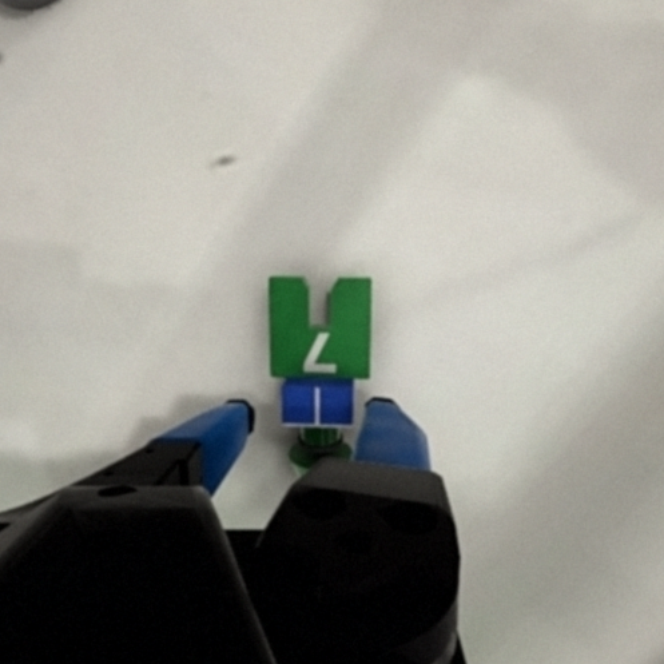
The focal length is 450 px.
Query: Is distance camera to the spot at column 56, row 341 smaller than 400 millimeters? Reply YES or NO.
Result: YES
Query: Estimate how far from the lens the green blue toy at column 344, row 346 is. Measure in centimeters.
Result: Approx. 14.2 centimeters
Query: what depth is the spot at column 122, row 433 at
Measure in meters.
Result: Approx. 0.171 meters
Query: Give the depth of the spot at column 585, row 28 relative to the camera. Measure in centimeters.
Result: Approx. 12.8 centimeters
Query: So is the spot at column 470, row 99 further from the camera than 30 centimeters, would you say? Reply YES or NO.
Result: NO
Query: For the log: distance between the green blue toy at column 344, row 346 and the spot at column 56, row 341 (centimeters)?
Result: Approx. 10.4 centimeters
